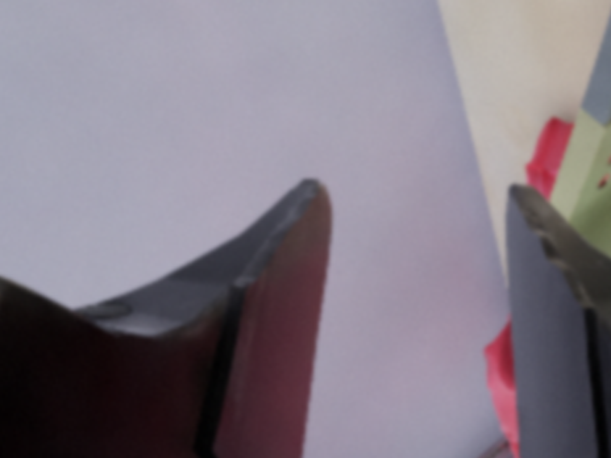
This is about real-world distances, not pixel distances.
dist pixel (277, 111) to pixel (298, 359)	27.2 centimeters
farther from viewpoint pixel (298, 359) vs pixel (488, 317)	Pixel (488, 317)
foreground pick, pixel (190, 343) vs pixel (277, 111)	Pixel (190, 343)
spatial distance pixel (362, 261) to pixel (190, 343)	39.0 centimeters
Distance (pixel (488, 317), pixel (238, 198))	27.4 centimeters
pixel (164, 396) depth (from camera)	6.6 centimeters
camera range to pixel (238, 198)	39.0 centimeters
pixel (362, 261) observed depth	45.9 centimeters
